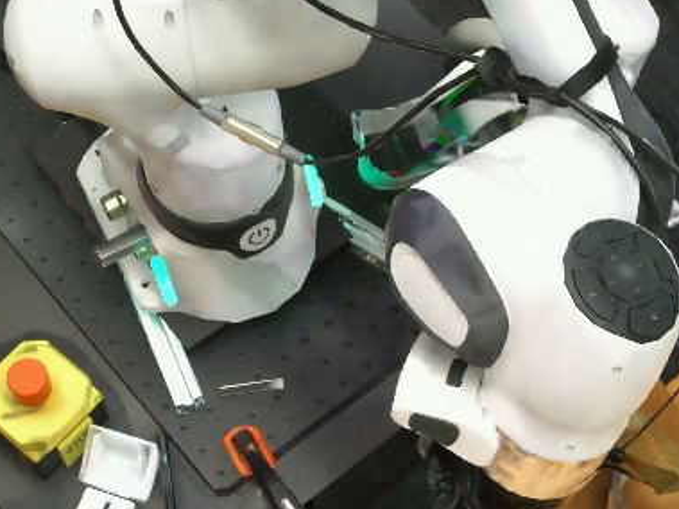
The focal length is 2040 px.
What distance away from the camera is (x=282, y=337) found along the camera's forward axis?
1.691 meters

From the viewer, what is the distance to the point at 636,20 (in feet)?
5.284

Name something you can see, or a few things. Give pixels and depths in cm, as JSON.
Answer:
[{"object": "white bracket", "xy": [113, 456], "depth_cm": 165.1}, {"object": "stop button", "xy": [51, 388], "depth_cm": 160.9}]

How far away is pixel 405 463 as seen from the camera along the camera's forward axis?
241.8 centimetres

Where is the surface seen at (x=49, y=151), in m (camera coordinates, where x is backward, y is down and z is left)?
(-1.751, -0.089, 0.250)

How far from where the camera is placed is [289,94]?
1.801 meters

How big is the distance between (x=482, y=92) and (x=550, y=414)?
64.1 cm

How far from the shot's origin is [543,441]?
1165 millimetres

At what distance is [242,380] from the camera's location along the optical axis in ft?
5.494

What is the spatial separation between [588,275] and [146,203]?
0.587 metres

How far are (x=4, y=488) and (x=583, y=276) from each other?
0.715 meters

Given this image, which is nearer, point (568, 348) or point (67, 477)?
point (568, 348)

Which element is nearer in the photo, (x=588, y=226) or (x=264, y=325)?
(x=588, y=226)

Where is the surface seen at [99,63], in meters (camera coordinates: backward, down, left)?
(-1.358, -0.127, 0.160)

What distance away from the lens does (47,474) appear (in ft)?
5.385

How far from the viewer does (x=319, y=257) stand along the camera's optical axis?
1694 mm

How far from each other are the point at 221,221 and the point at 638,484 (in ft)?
1.204

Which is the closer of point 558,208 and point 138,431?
point 558,208
